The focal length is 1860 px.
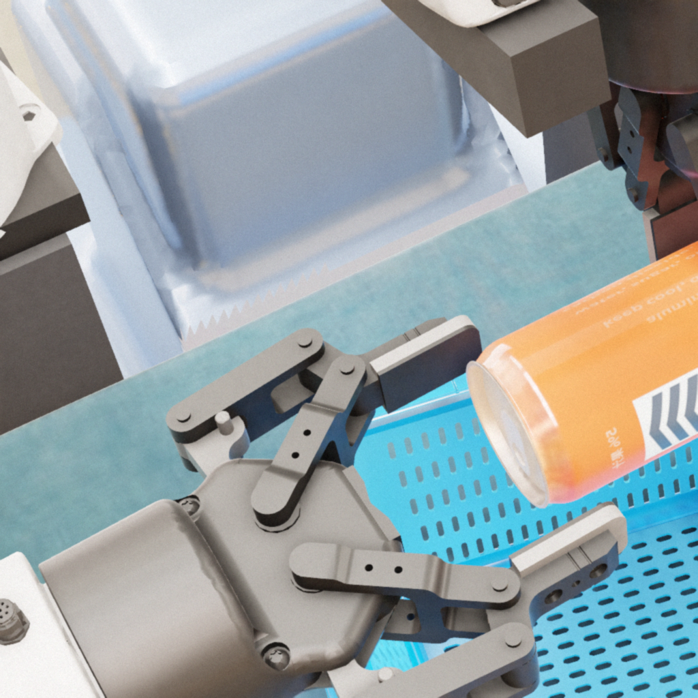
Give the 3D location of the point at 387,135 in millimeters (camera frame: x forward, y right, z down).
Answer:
(1154, 24, -132)

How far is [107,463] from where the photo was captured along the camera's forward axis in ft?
3.031

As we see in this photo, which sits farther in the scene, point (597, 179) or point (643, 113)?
point (597, 179)

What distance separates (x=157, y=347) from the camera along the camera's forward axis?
1.352 meters

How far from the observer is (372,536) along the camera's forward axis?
56.9 centimetres

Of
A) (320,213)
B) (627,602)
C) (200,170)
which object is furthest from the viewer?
(320,213)

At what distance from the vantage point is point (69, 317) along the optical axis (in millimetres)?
1061

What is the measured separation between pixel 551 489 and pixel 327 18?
55.2 centimetres

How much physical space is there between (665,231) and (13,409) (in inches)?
22.55

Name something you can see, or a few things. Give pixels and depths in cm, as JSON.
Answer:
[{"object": "orange drink can", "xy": [576, 381], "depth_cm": 56.9}]

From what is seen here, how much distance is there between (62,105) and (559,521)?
51.6cm

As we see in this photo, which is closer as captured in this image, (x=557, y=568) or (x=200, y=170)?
(x=557, y=568)

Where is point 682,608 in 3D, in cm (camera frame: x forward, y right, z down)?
(82.5, 14.8, 11.5)

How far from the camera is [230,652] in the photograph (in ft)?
1.767

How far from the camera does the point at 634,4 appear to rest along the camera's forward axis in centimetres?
49.4

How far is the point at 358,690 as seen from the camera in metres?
0.545

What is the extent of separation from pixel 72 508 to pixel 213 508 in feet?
1.118

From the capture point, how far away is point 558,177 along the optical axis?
136.3 centimetres
